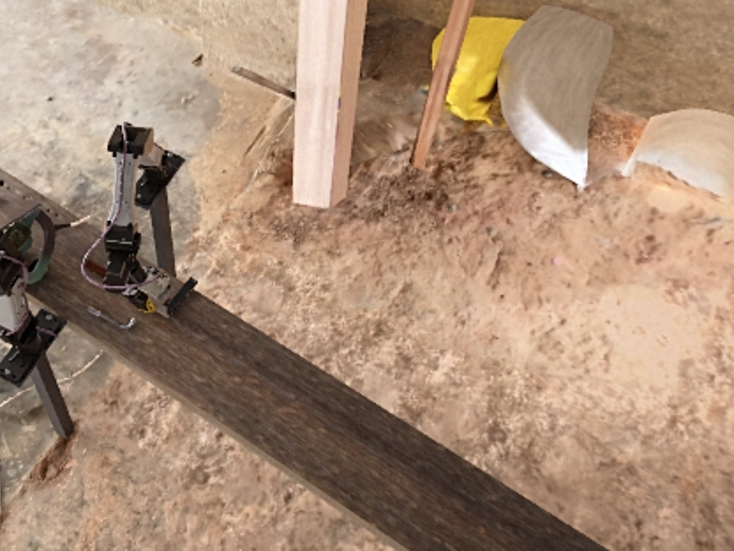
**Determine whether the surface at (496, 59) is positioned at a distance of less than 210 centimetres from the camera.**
no

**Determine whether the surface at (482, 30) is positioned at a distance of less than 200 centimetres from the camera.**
no

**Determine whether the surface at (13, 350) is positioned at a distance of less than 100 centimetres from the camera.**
no

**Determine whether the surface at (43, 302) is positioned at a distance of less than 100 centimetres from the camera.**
no

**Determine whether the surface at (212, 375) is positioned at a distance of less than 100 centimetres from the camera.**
no

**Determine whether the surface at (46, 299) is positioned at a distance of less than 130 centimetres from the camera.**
no

